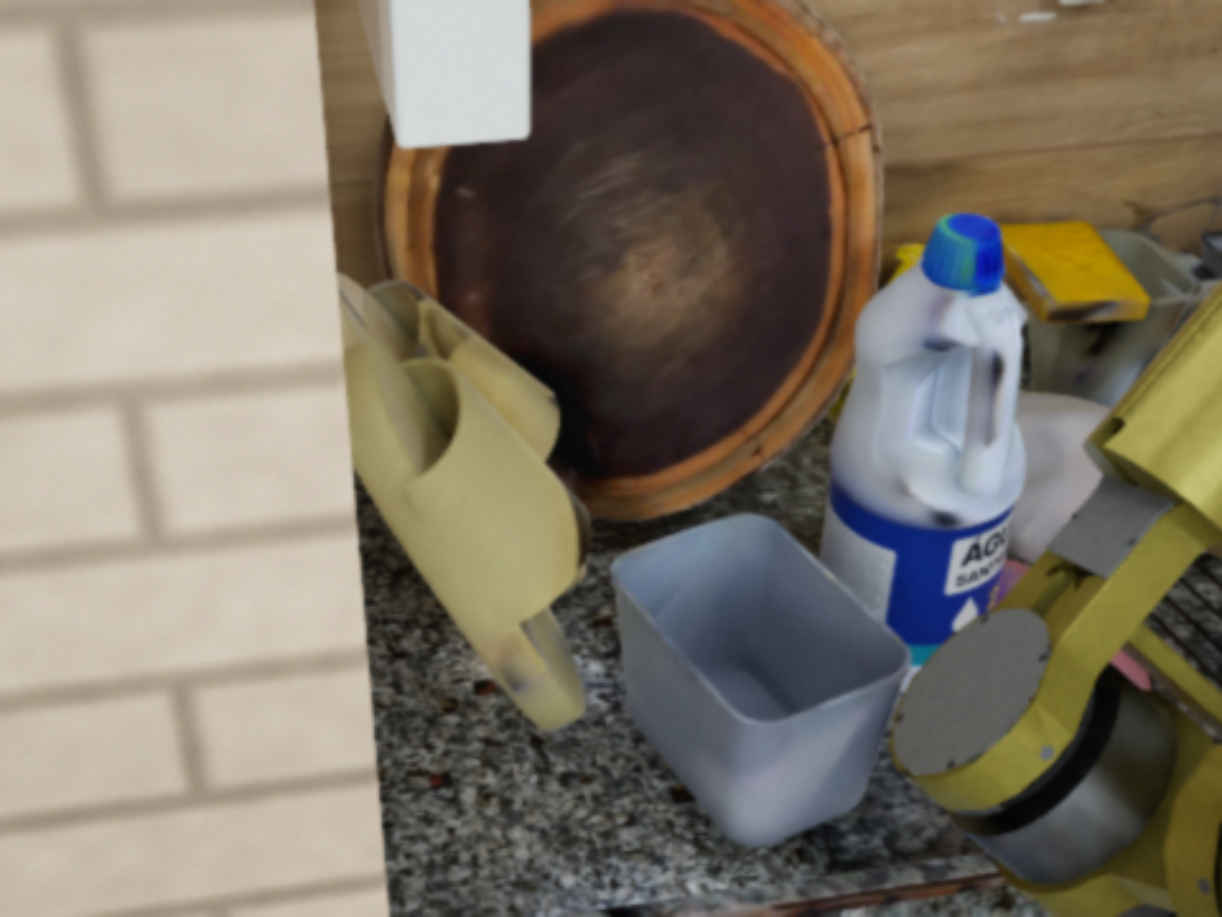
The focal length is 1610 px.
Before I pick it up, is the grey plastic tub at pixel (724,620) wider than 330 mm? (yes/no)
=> No
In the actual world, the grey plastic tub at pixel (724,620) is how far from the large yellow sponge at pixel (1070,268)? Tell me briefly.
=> Close to 382 mm.
